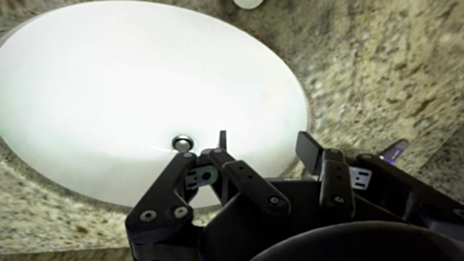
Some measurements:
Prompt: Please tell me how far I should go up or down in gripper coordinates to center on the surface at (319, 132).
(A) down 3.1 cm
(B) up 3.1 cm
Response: A

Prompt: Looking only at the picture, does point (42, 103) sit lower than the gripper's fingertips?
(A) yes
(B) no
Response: B

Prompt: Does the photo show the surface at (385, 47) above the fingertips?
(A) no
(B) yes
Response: B

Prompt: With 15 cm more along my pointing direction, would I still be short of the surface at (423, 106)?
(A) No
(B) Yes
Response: A

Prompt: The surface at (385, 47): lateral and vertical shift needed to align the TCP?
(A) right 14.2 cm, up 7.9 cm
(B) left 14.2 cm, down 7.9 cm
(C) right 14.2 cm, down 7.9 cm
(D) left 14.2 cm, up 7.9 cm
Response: A

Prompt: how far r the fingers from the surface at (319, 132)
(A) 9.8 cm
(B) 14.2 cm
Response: B

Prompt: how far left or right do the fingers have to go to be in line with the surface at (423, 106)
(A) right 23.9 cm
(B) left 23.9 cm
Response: A

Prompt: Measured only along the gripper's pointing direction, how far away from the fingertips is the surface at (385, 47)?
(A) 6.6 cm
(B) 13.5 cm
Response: A

